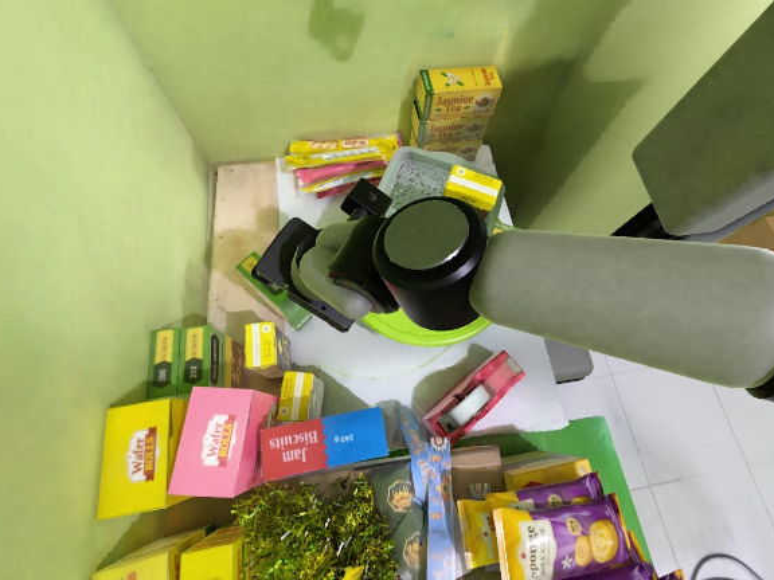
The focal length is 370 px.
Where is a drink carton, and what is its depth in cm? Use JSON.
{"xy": [258, 344], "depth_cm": 51.2}
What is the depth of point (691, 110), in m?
0.49
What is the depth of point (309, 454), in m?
0.40
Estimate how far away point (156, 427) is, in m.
0.38
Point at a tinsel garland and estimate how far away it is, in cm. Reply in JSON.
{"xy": [289, 560], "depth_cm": 35.6}
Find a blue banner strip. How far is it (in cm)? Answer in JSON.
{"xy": [437, 465], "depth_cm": 48.7}
